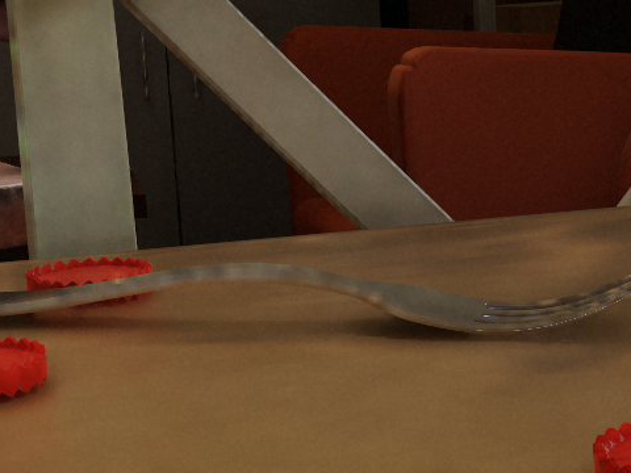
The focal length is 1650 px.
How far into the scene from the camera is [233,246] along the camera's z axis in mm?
475

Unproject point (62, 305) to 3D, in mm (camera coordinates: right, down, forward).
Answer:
(-59, 16, 382)

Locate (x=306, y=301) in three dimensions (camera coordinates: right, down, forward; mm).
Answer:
(-2, 16, 397)

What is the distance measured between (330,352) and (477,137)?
4.963 ft

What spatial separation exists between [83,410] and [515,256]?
0.16 meters

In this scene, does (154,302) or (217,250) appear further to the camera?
(217,250)

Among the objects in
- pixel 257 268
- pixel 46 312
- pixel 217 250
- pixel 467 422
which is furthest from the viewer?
pixel 217 250

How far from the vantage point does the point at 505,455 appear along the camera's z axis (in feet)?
0.89

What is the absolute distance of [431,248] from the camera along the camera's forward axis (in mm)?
455

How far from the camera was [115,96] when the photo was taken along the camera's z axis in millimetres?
520

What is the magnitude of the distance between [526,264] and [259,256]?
76mm

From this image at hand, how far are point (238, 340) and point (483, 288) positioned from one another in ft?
0.23

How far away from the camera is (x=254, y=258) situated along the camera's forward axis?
0.46 meters

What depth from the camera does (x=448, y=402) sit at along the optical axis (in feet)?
1.00

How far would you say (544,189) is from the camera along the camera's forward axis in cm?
186.8

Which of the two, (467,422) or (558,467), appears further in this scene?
(467,422)

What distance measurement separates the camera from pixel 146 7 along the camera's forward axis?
1.749 ft
